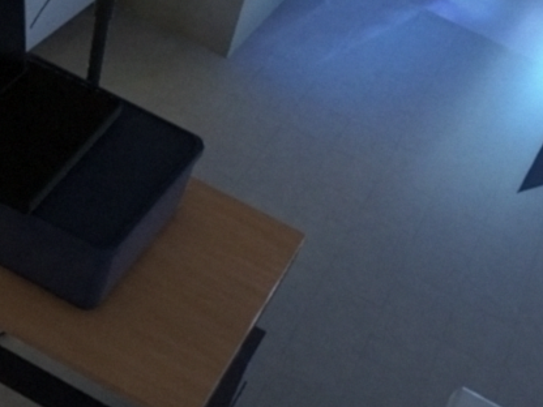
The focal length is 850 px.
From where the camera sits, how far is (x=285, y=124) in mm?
3576

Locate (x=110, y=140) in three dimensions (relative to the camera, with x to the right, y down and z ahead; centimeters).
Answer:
(-34.1, -13.3, 178.5)

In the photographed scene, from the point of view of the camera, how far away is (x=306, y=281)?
299.9 centimetres

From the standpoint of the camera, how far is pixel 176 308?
5.801 ft

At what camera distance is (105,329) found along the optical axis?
168.4 centimetres

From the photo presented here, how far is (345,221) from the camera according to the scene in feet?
10.722

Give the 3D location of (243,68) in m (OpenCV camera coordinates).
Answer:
(-0.127, -0.597, 3.769)

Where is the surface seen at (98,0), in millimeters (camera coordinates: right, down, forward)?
(-373, -436, 1822)

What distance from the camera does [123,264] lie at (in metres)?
1.721

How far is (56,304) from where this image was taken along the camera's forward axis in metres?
1.694

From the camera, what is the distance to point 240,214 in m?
2.013

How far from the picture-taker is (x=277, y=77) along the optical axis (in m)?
3.792
